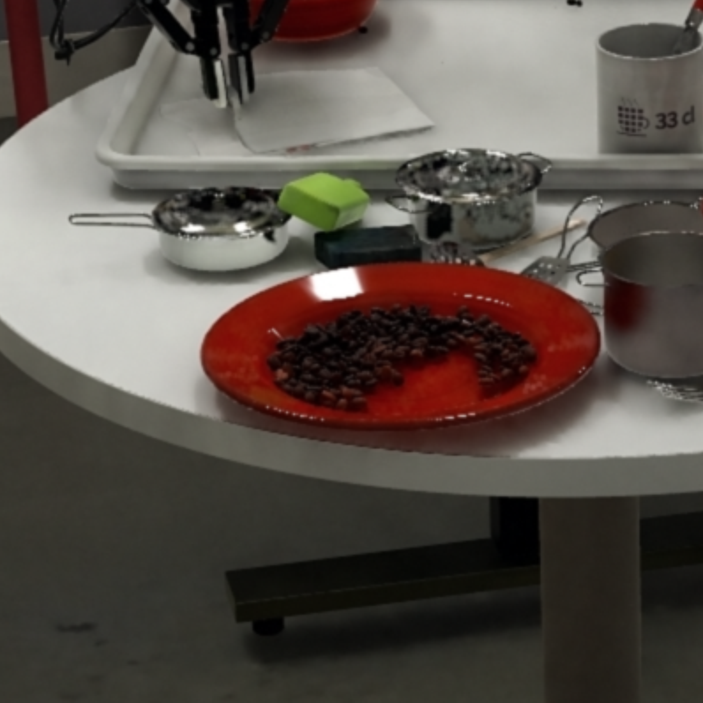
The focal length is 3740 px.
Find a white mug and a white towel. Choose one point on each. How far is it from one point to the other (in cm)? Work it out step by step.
White mug: pixel (661, 85), depth: about 267.9 cm
White towel: pixel (350, 96), depth: about 286.9 cm
Difference across the image: about 22.5 cm
Depth difference = 286.9 - 267.9 = 19.0 cm
Distance = sqrt(difference across the image^2 + depth difference^2) = sqrt(22.5^2 + 19.0^2) = 29.4 cm
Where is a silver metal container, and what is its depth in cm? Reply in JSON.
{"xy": [700, 301], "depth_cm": 238.1}
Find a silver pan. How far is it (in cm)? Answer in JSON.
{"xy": [491, 226], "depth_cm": 260.7}
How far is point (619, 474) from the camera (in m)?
2.310
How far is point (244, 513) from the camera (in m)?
3.875
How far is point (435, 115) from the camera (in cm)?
285.3
